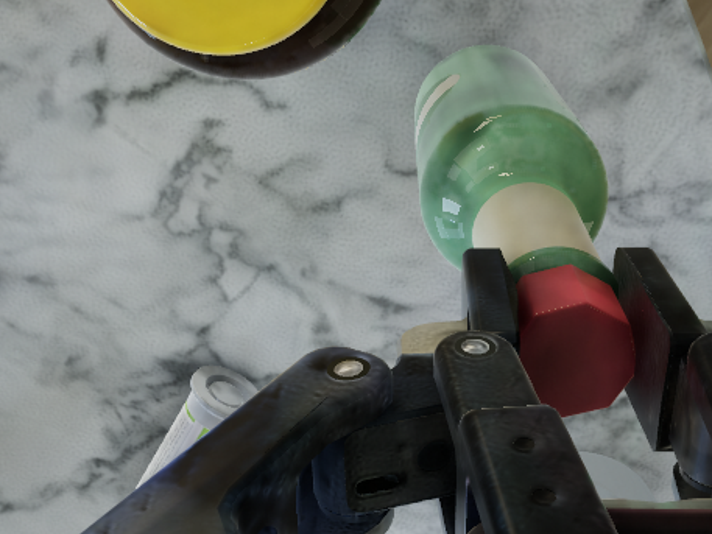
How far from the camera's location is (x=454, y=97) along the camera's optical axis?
0.248 metres

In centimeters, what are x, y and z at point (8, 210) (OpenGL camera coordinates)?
(-14.6, 2.4, -37.2)

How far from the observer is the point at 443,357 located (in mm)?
124

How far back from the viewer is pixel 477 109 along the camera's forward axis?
22.4 cm

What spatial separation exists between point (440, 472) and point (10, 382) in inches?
12.79

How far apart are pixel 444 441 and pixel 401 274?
25.5 cm

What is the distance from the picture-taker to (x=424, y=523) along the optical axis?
0.427 metres

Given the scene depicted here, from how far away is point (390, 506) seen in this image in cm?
12.6

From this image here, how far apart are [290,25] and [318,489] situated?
10.1 cm

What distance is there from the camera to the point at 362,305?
38.4cm

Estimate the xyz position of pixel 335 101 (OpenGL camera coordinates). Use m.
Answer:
(-0.008, 0.066, -0.351)

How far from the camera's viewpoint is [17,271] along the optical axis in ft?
1.253

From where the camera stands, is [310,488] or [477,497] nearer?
[477,497]

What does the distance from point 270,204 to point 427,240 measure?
0.223 feet

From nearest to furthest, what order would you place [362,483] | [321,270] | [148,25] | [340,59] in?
[362,483] → [148,25] → [340,59] → [321,270]

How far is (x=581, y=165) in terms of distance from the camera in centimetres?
21.3

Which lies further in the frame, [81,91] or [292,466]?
[81,91]
